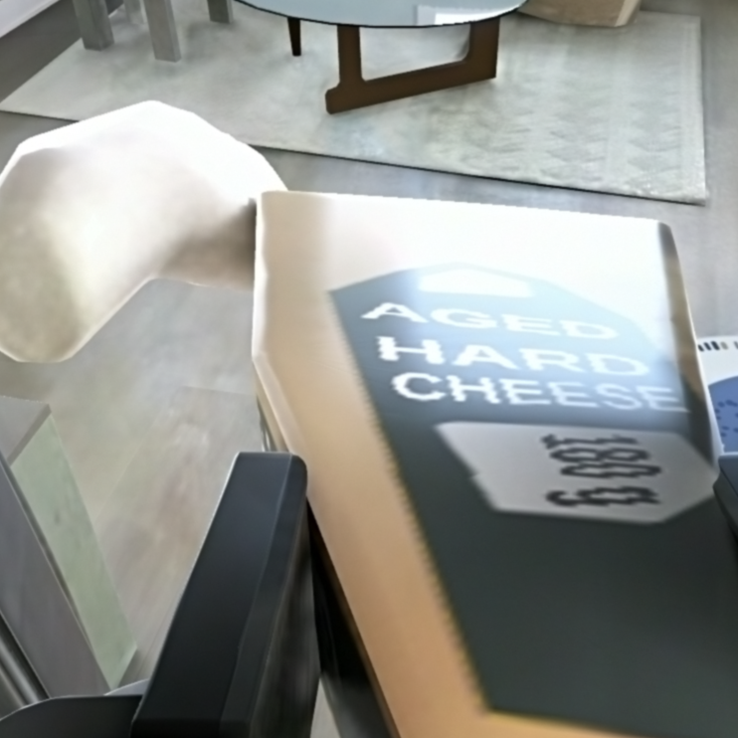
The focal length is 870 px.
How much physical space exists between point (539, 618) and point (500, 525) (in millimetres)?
10

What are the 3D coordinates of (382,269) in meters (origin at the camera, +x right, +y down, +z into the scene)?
(0.002, -0.014, 0.120)

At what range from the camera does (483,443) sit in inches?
3.12

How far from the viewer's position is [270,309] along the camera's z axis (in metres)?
0.108

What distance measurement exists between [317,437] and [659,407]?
0.034 m

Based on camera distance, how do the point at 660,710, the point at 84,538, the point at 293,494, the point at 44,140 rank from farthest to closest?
the point at 84,538, the point at 44,140, the point at 293,494, the point at 660,710

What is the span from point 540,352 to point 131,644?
1.782 meters

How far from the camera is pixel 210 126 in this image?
6.15 inches

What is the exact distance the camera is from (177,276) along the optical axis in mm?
144

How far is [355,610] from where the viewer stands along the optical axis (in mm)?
61

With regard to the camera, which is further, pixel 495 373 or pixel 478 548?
pixel 495 373

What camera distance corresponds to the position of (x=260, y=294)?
0.113 meters

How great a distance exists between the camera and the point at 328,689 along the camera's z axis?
80 mm

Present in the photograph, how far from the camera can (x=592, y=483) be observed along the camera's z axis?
7.3 cm

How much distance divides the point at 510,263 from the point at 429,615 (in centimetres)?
7.2

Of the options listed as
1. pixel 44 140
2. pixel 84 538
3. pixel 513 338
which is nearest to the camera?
pixel 513 338

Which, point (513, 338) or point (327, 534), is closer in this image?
point (327, 534)

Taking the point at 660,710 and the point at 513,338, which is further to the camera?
the point at 513,338

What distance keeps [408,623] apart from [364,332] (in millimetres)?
48

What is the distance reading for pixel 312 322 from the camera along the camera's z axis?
10.5 centimetres

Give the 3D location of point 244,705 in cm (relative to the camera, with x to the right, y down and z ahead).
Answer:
(-0.7, 2.0, 5.0)

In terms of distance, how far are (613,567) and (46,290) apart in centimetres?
7.9

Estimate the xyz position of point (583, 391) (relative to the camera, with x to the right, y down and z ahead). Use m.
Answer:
(0.022, 0.002, 0.088)
